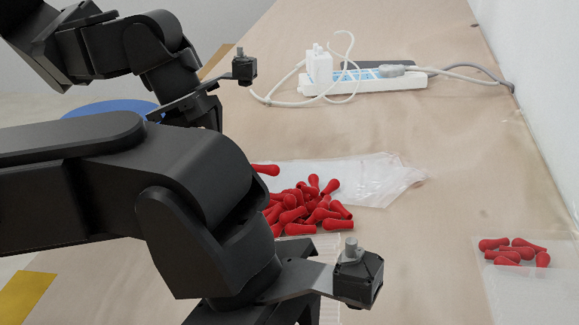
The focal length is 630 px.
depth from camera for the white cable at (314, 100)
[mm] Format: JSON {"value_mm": 1124}
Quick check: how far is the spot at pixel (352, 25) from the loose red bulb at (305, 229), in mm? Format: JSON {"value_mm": 994}
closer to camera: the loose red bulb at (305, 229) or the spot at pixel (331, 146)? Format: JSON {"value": "loose red bulb at (305, 229)"}
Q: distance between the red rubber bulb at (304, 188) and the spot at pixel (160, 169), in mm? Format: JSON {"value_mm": 423}
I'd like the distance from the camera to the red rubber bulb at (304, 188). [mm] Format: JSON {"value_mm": 792}
